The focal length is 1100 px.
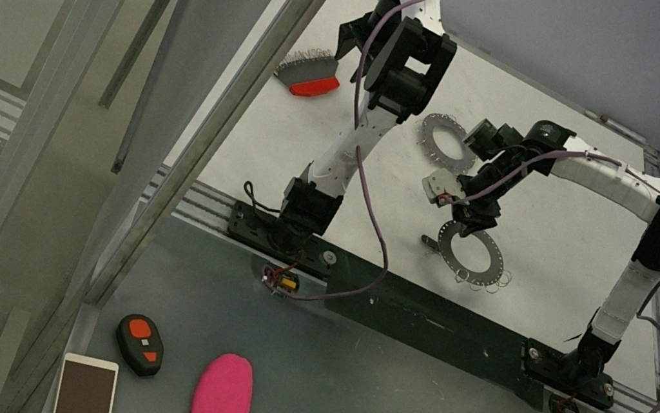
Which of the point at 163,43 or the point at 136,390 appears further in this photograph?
the point at 163,43

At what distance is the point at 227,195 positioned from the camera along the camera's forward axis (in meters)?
1.898

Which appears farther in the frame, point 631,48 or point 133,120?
point 631,48

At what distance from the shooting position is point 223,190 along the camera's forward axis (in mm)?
1896

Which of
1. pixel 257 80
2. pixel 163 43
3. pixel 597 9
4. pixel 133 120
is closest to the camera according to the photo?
pixel 257 80

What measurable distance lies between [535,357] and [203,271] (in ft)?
2.147

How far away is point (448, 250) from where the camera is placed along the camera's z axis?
1948 mm

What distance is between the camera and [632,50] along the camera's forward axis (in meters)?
2.456

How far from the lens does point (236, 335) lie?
1.741 m

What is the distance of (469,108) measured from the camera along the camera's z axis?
2365 millimetres

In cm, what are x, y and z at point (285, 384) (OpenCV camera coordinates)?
(-7.0, 28.1, 173.8)

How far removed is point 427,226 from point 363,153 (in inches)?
16.35

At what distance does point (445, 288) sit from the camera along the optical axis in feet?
6.671

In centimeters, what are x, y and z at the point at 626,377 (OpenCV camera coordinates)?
(58.1, 33.4, 215.0)

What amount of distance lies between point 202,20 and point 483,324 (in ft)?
2.540

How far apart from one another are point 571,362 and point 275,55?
3.403 feet

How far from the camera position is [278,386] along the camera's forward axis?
172.9cm
